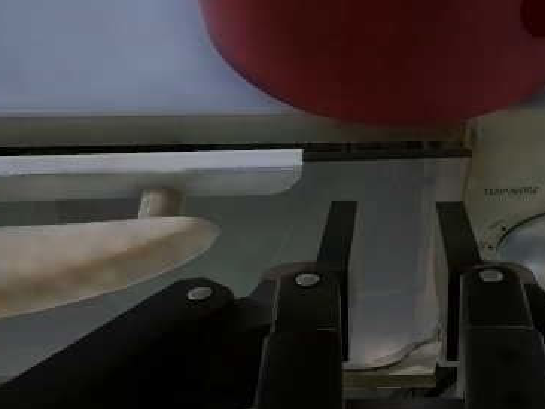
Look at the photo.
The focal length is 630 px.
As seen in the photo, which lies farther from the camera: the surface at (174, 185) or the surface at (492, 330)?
surface at (174, 185)

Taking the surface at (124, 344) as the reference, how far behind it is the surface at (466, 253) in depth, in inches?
0.9

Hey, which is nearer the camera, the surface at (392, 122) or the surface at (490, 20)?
surface at (490, 20)

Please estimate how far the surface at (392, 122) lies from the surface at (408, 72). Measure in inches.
0.7

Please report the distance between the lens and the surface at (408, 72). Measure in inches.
5.4

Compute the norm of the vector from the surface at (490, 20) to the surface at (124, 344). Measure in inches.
3.6

